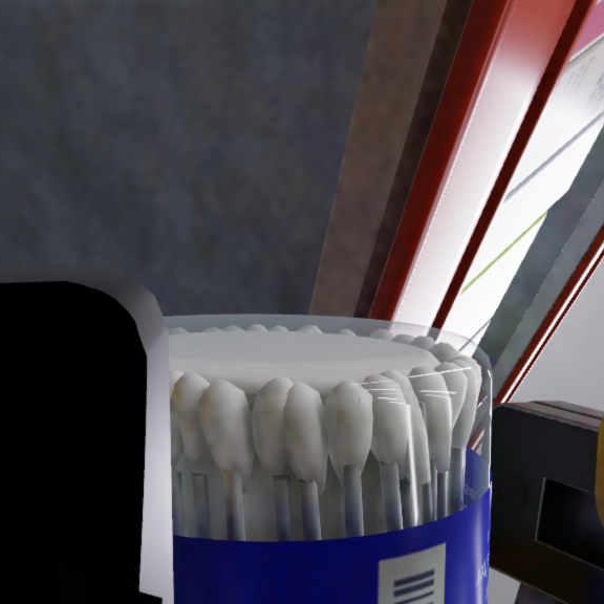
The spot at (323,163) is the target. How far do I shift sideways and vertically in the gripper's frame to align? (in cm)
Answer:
right by 1.9 cm, up by 4.4 cm
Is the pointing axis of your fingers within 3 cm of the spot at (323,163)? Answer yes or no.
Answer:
no
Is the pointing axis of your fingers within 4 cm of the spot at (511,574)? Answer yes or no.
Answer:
no
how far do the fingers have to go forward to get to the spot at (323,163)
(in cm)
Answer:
12.9 cm
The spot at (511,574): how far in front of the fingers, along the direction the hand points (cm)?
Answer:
7.0 cm
